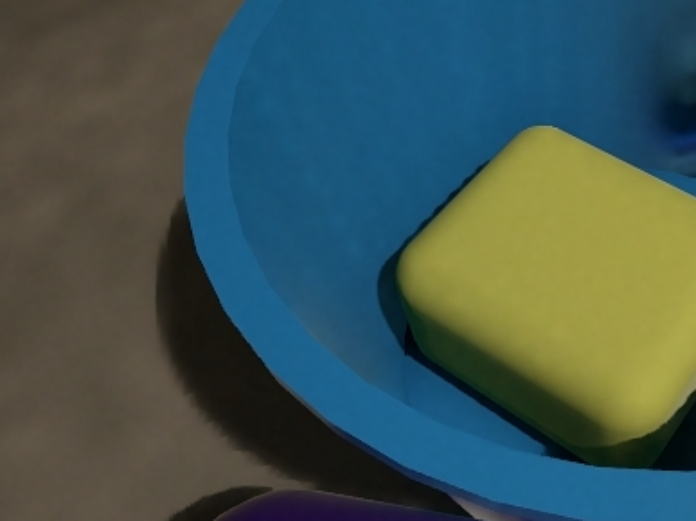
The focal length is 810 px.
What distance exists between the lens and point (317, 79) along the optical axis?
202 millimetres

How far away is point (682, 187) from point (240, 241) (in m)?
0.170

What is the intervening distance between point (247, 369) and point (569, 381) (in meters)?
0.118

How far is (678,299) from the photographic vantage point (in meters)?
0.181

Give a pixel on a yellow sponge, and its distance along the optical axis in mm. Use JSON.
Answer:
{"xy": [581, 277], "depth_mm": 191}

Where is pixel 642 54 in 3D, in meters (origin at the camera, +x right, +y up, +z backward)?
(0.090, 0.064, -0.236)

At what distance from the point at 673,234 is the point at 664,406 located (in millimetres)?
45

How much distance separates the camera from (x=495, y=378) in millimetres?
206

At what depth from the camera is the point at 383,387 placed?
210mm

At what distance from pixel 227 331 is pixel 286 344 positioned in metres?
0.145

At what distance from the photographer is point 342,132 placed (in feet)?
0.702

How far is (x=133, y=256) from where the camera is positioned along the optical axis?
30.5cm

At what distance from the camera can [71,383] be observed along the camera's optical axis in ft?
0.919

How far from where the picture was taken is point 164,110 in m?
0.346

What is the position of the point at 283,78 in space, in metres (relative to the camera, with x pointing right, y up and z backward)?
(-0.012, 0.040, -0.191)
